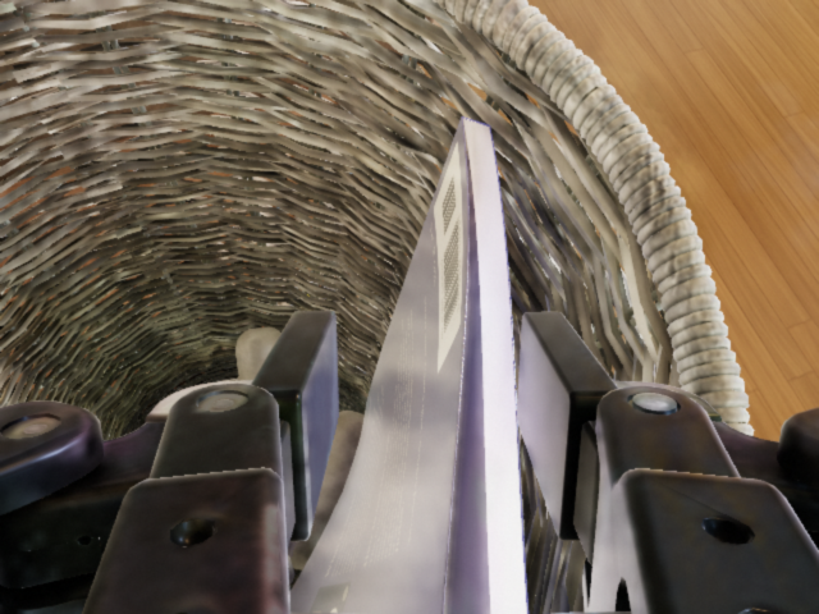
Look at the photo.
Prompt: For this image, determine the depth of the purple book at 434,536. Tell me briefly.
Response: Looks like 5.6 inches.

Prompt: What's the approach distance from the fingertips to the surface at 50,279? Tell me briefly.
Response: Approximately 6.4 inches.

Prompt: What is the distance that the fingertips are from the surface at 627,329? Tell me briefly.
Response: approx 2.4 inches

Prompt: How much higher or lower than the tool line is the purple book, as seen by the wrist camera? Tell me briefly.
Response: 1.7 inches down in the wrist view.

Prompt: Verify: TCP axis passes within 1 inch of the surface at 488,104. Reply YES or NO.
Response: NO

Prompt: How far does the arm still need to advance before the fingertips are even with the surface at 488,104? Tell me briefly.
Response: 3.2 inches along the approach axis.

Prompt: Left/right offset of the surface at 50,279 with respect to the end effector? Tell me briefly.
Response: Close to 6.2 inches left.

